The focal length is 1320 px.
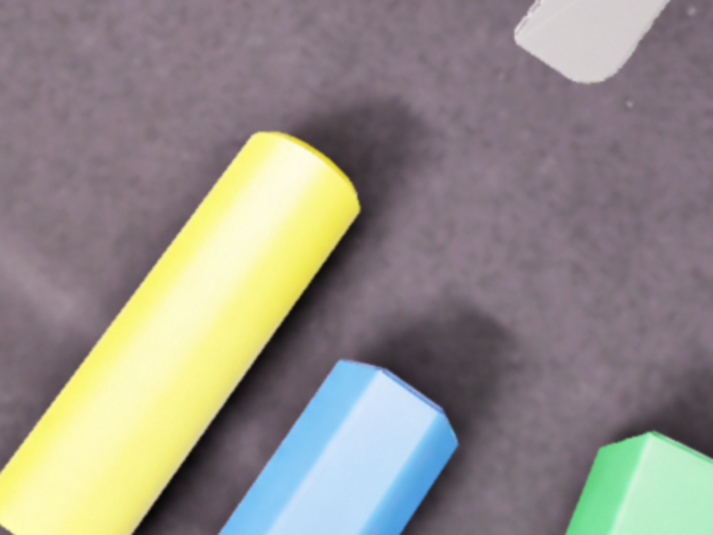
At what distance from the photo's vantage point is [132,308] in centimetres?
14.5

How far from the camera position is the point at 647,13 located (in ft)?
0.335

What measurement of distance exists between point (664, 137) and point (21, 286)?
0.084 meters

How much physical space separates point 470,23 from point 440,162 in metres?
0.020

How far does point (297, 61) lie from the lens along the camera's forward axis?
0.170 metres

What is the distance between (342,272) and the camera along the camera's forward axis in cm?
16.4

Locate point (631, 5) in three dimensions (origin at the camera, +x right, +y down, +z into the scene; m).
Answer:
(0.020, -0.020, 0.102)

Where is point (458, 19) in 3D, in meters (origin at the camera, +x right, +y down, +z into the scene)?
(0.013, -0.032, 0.175)

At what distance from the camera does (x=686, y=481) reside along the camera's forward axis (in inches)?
5.87

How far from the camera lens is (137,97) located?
0.540ft

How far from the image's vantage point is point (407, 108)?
0.561 feet

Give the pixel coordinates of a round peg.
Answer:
(280, 181)

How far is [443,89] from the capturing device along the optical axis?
17.2 cm
